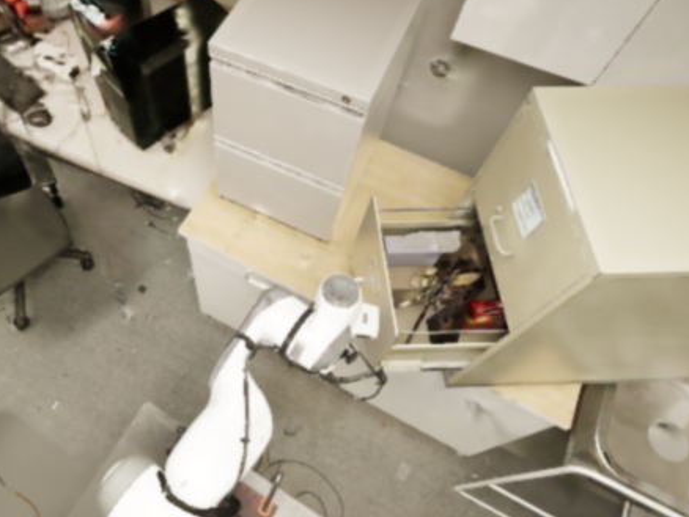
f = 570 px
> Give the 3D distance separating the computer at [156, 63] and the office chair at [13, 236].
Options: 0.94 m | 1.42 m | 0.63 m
0.94 m
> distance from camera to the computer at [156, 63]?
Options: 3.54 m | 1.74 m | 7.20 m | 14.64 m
1.74 m
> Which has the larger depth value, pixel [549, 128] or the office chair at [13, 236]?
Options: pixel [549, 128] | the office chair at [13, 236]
the office chair at [13, 236]
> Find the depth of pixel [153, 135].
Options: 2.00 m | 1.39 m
2.00 m
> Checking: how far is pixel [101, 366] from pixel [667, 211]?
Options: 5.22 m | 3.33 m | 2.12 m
2.12 m
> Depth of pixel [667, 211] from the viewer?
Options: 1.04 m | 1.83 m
1.04 m
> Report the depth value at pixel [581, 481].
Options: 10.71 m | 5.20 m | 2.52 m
2.52 m
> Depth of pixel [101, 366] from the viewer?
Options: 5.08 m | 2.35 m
2.35 m
